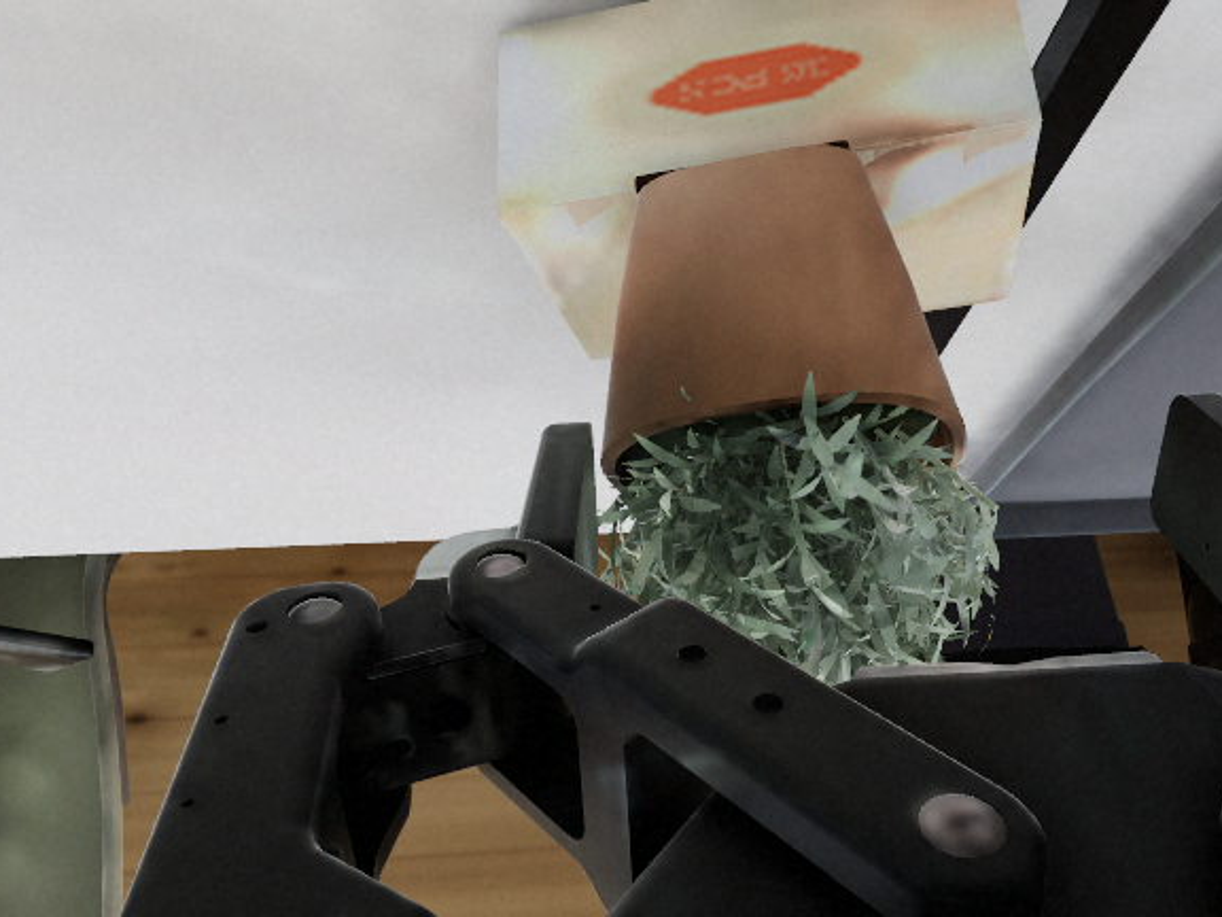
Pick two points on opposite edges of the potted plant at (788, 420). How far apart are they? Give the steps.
Actual span ≈ 7.7 cm
Edges: (600, 455), (950, 390)
Span in the image = √((950 − 600)² + (455 − 390)²) = 356 px
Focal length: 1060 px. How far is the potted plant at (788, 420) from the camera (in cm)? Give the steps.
Distance = focal length × actual span ÷ span in the image = 1060 × 7.7 ÷ 356 = 22.9 cm
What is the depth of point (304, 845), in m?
0.079
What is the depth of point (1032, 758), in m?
0.089
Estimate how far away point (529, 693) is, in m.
0.115
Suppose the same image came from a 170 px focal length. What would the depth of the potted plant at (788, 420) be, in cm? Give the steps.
Distance = focal length × actual span ÷ span in the image = 170 × 7.7 ÷ 356 = 3.7 cm
